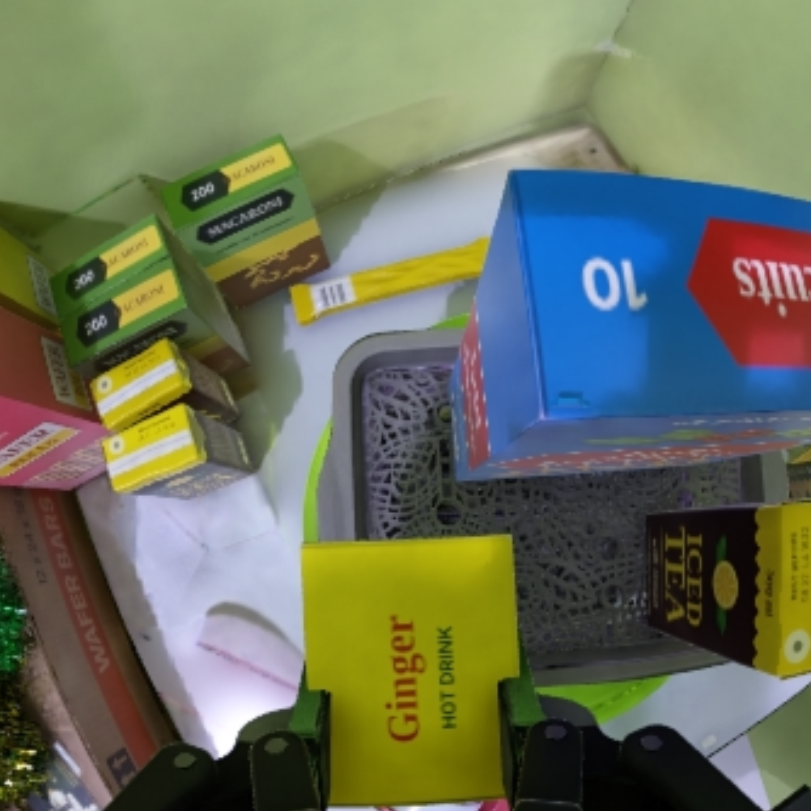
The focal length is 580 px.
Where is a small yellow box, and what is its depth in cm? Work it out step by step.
Location: (433, 654)
Edge pixels: (306, 676), (519, 667)
Size in the image = sqrt((519 - 306)**2 + (676 - 667)**2) = 213 px
Actual size ~ 4.9 cm
Depth = focal length * actual size / size in the image = 580 * 4.9 / 213 = 13.3 cm
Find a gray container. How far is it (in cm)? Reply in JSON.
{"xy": [343, 460], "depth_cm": 28.7}
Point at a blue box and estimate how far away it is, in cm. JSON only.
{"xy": [770, 299], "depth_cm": 10.2}
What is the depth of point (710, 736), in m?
0.446
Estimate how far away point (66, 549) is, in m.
0.434
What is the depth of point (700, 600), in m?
0.230
